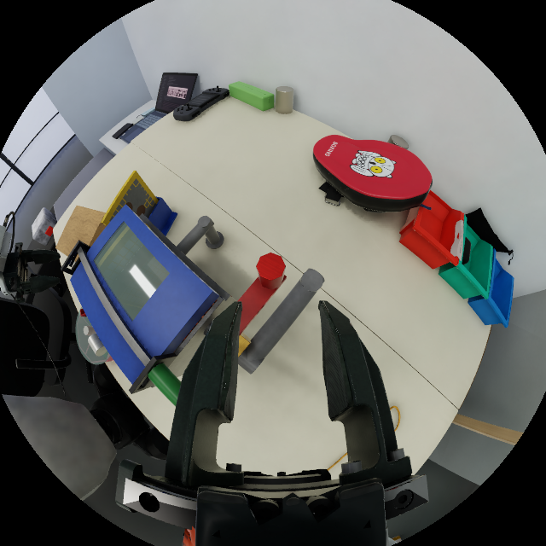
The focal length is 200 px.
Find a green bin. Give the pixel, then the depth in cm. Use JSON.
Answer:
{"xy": [471, 286], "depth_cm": 28.0}

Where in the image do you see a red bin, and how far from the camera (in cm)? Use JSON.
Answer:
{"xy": [446, 239], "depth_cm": 33.0}

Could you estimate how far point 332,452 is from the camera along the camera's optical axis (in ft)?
0.82

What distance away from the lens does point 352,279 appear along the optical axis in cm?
33.8

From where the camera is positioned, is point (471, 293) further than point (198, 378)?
Yes

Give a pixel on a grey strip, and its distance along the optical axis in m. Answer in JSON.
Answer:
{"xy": [114, 311], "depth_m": 0.131}

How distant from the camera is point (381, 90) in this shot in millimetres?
280

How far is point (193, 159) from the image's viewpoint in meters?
0.42

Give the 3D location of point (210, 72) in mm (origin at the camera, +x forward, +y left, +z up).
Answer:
(503, 248, 793)

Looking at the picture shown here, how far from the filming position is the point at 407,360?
295 millimetres

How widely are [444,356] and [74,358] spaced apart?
6.647ft

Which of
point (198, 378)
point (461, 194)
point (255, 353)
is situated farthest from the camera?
point (461, 194)

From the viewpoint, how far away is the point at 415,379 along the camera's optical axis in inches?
11.15

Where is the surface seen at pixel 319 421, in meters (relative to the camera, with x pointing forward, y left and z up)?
(0.269, -0.076, -0.245)

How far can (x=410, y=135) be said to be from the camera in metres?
0.32

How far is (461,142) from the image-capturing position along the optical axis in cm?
23.5

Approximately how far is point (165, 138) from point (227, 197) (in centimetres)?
33.8

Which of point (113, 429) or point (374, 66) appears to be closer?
point (374, 66)

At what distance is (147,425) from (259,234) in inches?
21.67

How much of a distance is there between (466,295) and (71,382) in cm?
224.1

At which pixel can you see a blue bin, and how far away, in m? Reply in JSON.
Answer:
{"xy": [500, 281], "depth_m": 0.305}

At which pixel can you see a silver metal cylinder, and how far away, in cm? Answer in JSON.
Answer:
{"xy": [287, 104], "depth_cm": 44.1}

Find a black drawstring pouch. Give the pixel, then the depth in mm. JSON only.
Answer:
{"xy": [486, 233], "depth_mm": 305}
